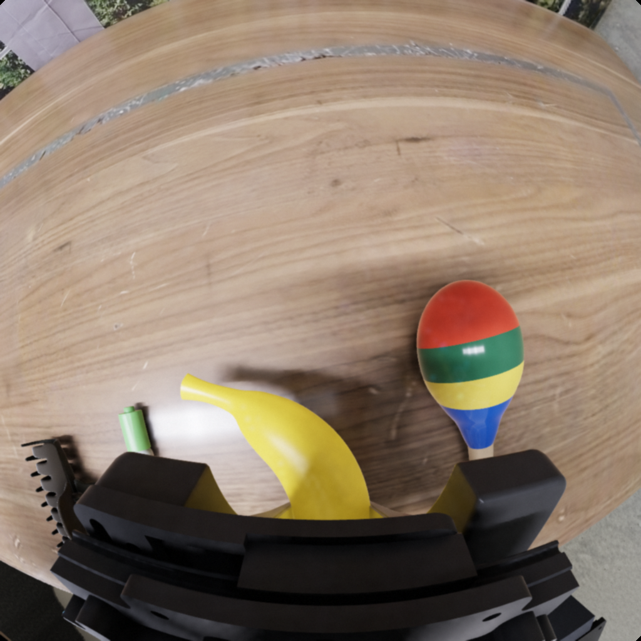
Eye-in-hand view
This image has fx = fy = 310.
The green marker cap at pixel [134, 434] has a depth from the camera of 156 millimeters.
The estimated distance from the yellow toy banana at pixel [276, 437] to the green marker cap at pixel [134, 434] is 103 millimeters.
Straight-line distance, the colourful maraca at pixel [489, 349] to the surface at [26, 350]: 328 millimeters.
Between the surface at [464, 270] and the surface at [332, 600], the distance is 192 millimeters.
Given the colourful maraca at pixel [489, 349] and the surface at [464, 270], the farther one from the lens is the surface at [464, 270].
